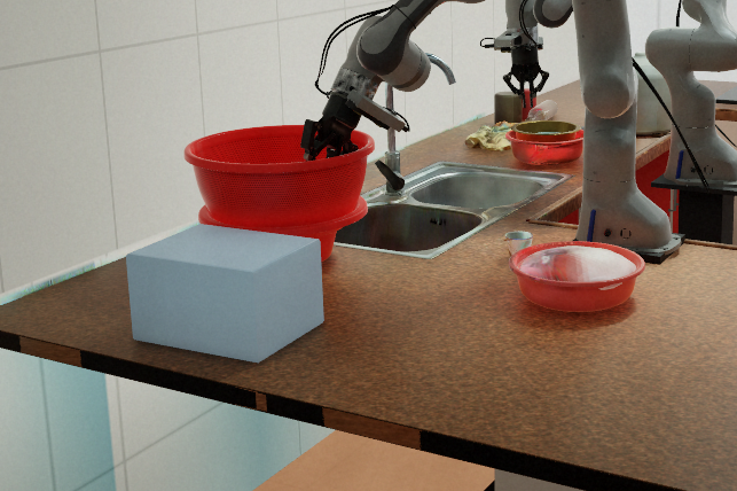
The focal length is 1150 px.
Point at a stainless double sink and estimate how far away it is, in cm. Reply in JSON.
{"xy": [475, 199], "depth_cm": 318.5}
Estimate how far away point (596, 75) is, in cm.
228.7
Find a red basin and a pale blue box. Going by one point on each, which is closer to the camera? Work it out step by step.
Red basin: at (558, 157), depth ≈ 316.7 cm
Pale blue box: at (238, 281), depth ≈ 186.1 cm
Compare the depths: 186.1 < 316.7
Closer: pale blue box
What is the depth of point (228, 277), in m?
1.868
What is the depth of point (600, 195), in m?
2.398
